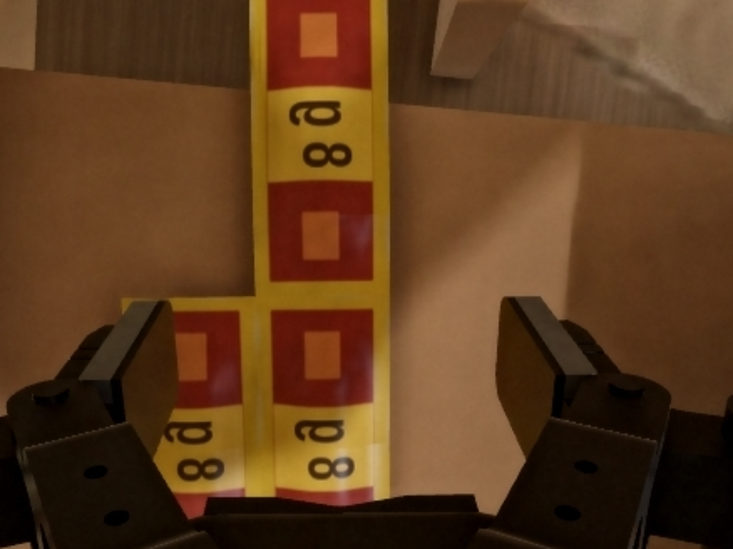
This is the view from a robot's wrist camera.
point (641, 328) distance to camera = 243 millimeters
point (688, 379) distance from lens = 245 millimeters
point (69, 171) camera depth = 231 millimeters
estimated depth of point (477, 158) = 236 millimeters
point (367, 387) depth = 234 millimeters
